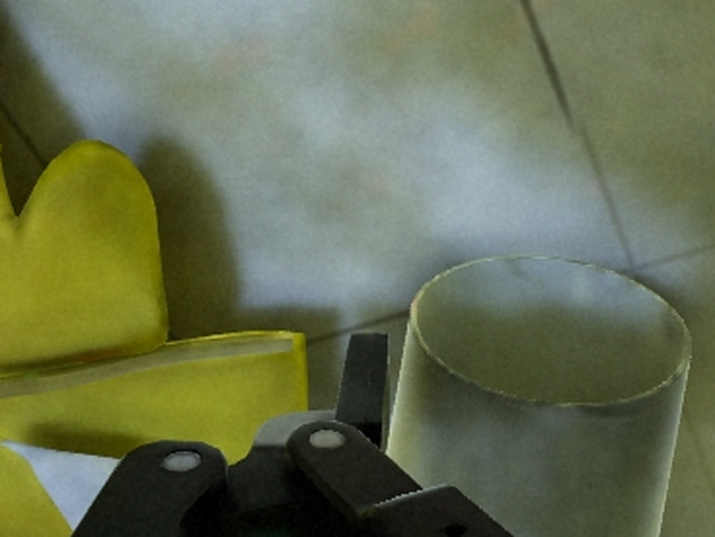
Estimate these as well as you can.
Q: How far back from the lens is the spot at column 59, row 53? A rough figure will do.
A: 18 centimeters
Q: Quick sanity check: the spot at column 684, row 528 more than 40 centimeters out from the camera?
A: No
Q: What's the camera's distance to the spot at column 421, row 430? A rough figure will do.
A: 17 centimeters
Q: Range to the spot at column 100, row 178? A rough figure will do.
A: 16 centimeters
